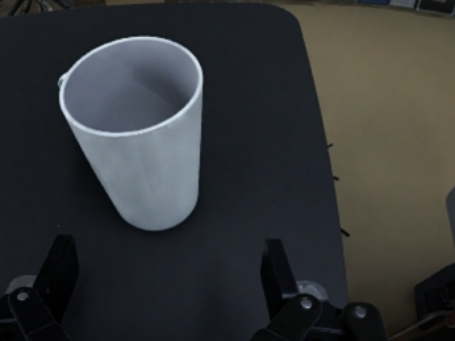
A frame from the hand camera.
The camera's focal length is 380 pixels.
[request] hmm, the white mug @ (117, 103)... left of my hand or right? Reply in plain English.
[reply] The white mug @ (117, 103) is positioned to the gripper's left.
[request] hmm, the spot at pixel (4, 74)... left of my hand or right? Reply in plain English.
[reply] The spot at pixel (4, 74) is positioned to the gripper's left.
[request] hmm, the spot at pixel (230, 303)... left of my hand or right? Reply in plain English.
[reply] The spot at pixel (230, 303) is positioned to the gripper's right.
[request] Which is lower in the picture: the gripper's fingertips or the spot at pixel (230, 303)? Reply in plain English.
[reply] In the picture, the spot at pixel (230, 303) appears lower than the gripper's fingertips.
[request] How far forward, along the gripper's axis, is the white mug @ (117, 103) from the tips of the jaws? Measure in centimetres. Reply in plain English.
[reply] In the pointing direction, the distance still to close between the jaws and the white mug @ (117, 103) is 11 centimetres.
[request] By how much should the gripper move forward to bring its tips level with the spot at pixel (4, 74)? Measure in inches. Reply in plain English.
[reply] Depth-wise, along the approach, the spot at pixel (4, 74) lies in front of the fingers by 11 inches.
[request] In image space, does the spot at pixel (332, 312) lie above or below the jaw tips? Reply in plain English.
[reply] In the image, the spot at pixel (332, 312) is below the jaw tips.
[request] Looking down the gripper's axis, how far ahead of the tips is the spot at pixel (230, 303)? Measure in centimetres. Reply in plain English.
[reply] The spot at pixel (230, 303) lies ahead of the gripper tips, along the gripper axis, by 4 centimetres.
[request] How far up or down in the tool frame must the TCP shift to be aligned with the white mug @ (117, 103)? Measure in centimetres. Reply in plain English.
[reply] The up/down offset of the white mug @ (117, 103) from the tool axis, in the gripper's frame, is 3 centimetres up.
